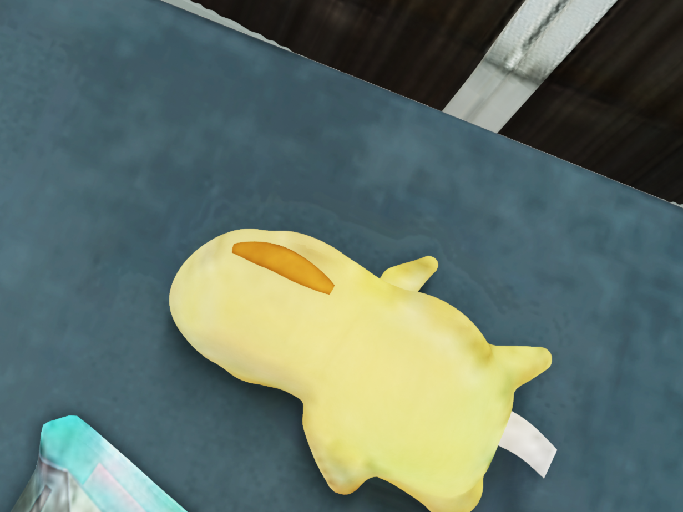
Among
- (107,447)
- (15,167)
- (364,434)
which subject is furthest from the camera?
(15,167)

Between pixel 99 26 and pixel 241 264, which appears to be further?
pixel 99 26

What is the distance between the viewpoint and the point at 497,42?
4.162 feet

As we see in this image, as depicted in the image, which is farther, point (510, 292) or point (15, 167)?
point (510, 292)

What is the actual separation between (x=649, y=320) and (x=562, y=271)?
0.220ft

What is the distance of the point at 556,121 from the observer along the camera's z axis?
1.380 m

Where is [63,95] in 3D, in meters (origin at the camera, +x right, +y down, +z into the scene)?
(-0.170, -0.098, 0.690)

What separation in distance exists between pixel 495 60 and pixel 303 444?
2.442 ft

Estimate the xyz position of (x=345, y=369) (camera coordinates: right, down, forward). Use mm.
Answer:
(2, 59, 584)

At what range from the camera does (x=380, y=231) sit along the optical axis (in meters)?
0.714

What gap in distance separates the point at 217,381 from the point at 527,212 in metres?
0.235

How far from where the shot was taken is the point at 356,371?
580mm

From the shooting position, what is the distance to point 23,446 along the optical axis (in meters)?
0.623

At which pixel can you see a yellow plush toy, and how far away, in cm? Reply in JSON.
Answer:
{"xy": [340, 341], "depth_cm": 59.2}

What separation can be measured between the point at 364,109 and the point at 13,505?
32.6 cm

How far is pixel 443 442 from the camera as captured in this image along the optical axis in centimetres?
58.0

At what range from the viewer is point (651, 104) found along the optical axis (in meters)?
1.309

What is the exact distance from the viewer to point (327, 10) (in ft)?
4.451
